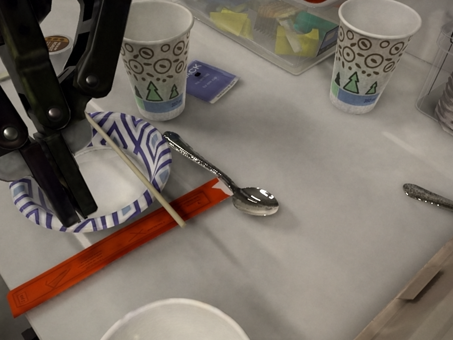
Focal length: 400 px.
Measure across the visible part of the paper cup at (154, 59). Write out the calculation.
Actual size ≈ 7.2 cm
Edges: (121, 56), (187, 63)
Size in the image = √((187 - 121)² + (63 - 56)²) = 66 px
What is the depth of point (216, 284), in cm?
34.8
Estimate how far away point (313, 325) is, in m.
0.326
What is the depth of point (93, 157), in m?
0.438
